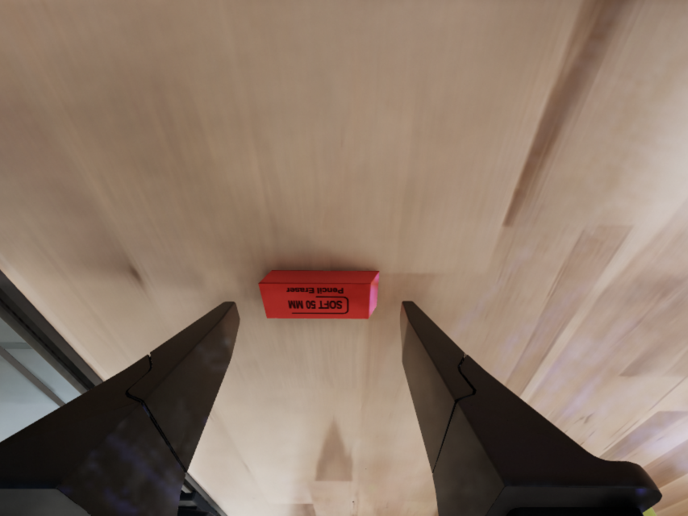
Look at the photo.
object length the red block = 44 mm
